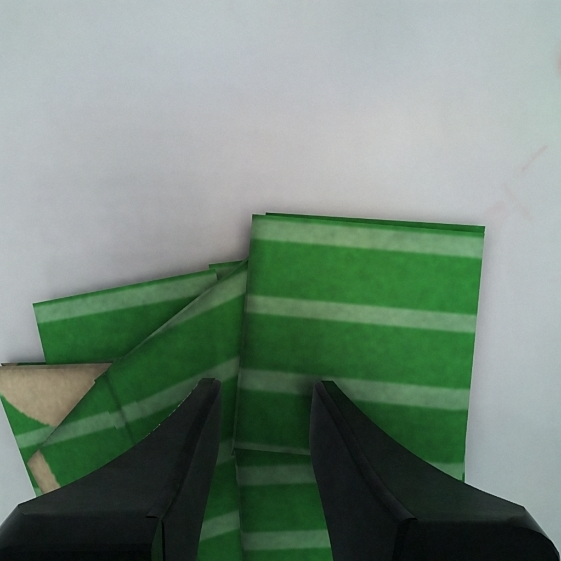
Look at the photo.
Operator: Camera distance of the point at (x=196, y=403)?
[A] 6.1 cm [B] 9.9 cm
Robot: B
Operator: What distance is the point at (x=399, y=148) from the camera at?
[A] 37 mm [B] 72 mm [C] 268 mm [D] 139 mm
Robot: D
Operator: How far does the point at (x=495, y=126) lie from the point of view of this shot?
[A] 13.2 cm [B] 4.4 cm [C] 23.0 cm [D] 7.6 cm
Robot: A
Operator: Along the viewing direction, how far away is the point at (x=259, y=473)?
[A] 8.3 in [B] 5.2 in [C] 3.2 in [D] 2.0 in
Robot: B
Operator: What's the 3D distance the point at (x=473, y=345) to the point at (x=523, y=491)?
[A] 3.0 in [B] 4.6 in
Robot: A
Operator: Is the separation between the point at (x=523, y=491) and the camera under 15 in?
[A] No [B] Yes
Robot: B
